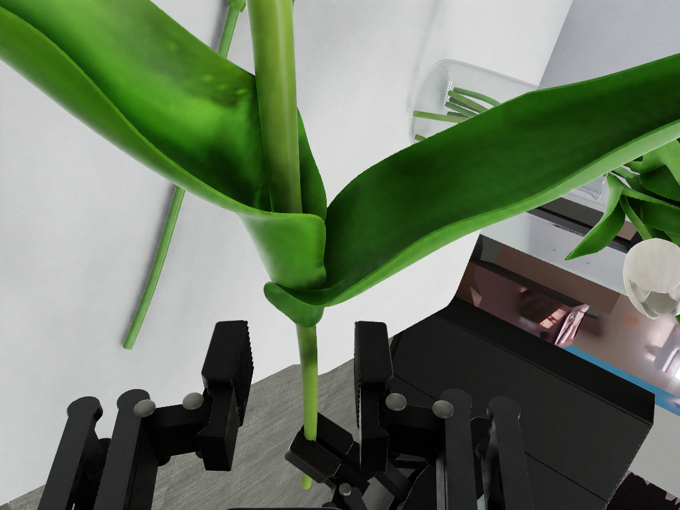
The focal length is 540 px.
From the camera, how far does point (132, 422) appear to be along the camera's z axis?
0.115 metres

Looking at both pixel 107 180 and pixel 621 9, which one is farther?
pixel 621 9

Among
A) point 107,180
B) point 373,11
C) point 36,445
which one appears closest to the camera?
point 107,180

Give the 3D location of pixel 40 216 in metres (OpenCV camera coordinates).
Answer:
(-0.126, -0.016, 0.228)

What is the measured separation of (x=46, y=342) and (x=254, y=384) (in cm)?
181.3

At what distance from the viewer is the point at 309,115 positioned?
0.351 m

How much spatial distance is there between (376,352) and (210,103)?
0.082m

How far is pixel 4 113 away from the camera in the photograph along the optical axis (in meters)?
0.199

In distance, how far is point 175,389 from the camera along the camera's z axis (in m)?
0.356

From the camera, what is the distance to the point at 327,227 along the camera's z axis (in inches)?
4.11

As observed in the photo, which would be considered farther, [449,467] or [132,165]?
[132,165]

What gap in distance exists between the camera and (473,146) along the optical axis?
0.253ft

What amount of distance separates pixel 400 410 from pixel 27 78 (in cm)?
9.7

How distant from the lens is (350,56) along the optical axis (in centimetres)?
36.1

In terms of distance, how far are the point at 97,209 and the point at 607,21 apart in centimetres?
74.0

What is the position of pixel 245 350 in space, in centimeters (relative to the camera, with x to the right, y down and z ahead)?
(-2.4, 2.4, 13.7)

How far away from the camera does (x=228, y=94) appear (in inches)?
2.53
